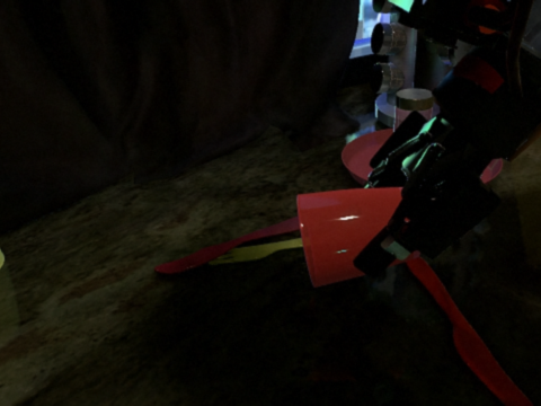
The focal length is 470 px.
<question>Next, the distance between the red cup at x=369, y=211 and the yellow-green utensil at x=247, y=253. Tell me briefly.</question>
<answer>approx 149 millimetres</answer>
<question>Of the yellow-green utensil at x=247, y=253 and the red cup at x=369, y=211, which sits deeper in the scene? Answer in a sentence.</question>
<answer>The yellow-green utensil is more distant.</answer>
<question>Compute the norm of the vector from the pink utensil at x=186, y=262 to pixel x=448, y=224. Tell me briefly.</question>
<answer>About 242 millimetres, straight-line.</answer>
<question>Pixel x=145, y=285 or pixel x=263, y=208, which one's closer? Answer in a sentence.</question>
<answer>Pixel x=145, y=285 is nearer.</answer>
